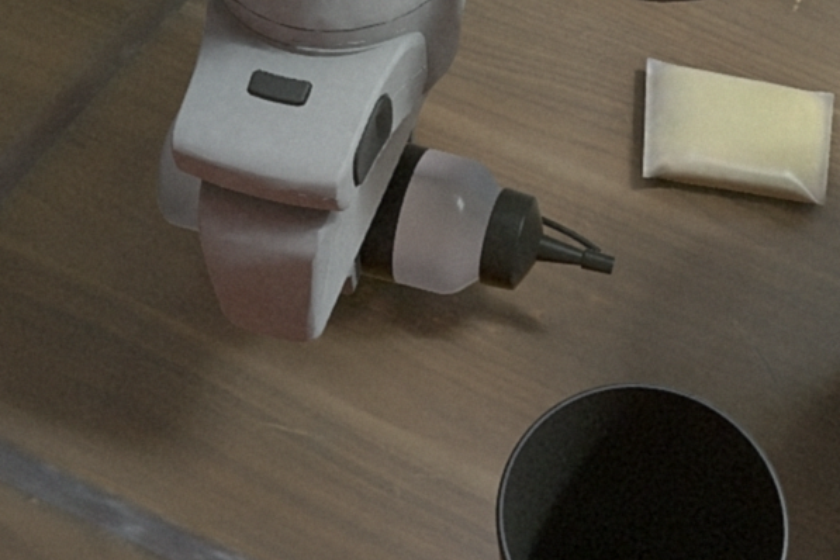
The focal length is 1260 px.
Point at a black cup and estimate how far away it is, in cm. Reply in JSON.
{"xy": [609, 521], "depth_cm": 49.0}
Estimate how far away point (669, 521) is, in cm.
47.3
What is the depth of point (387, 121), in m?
0.448
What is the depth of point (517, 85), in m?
0.694
